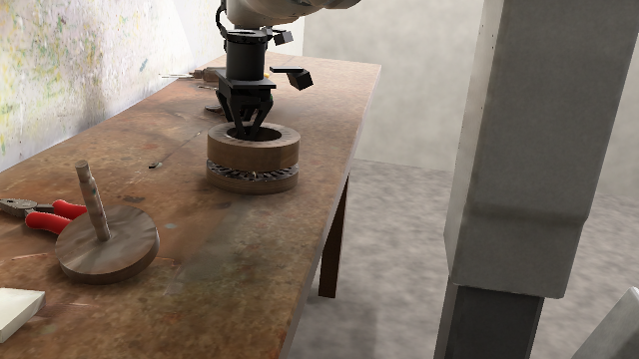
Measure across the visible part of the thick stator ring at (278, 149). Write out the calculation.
True size ≈ 13.3 cm
Edges: (206, 145), (299, 148)
Size in the image = √((299 − 206)² + (148 − 145)²) = 93 px
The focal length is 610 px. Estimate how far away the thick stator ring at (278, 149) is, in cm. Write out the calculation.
Depth = focal length × true size ÷ size in the image = 610 × 13.3 ÷ 93 = 87.2 cm
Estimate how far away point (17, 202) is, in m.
0.73
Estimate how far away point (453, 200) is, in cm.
91.2
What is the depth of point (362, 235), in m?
2.54
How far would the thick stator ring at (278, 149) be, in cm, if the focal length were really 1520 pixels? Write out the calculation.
Depth = focal length × true size ÷ size in the image = 1520 × 13.3 ÷ 93 = 217.4 cm
